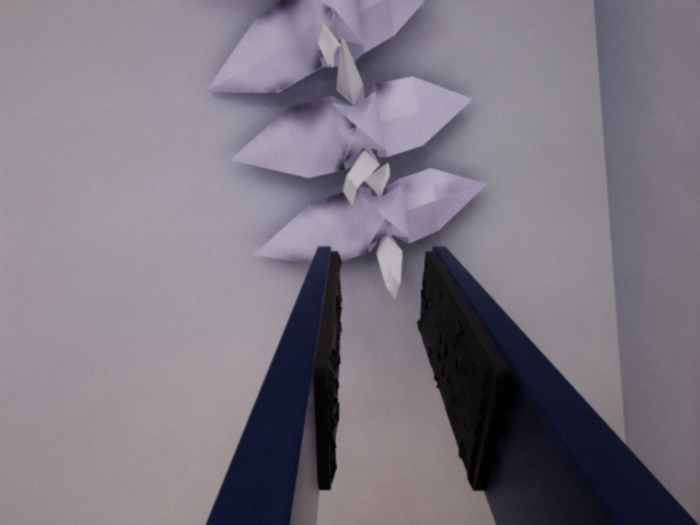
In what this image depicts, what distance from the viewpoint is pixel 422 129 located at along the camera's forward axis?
0.115 metres

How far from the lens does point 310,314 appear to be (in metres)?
0.063

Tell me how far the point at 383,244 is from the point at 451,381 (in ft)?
0.190

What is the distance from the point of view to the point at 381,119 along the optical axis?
0.372ft

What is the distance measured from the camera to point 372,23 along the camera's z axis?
0.107m

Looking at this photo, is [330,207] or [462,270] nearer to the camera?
[462,270]

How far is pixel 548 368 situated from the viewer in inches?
1.93

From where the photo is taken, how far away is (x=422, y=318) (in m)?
0.099

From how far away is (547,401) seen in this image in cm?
4.3

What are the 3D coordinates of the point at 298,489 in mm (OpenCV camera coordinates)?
(-5, 23, 35)

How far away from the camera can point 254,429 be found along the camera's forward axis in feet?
0.129

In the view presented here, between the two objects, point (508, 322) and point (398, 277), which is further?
point (398, 277)

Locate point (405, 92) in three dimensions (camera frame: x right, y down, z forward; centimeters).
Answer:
(1.7, -5.4, 11.2)

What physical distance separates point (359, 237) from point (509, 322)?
6.9cm

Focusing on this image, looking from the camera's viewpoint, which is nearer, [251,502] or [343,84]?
[251,502]

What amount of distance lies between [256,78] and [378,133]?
0.045 meters

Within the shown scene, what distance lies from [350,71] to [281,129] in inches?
1.16
